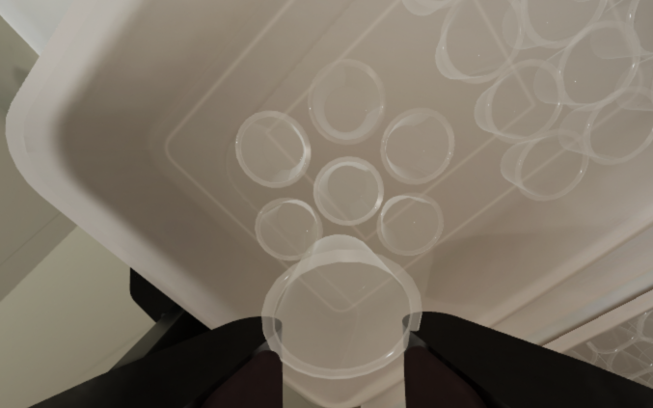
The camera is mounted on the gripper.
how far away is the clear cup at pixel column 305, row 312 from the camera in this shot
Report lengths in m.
0.083
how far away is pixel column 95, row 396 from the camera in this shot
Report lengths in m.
0.046
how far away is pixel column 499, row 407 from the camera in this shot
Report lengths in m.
0.036
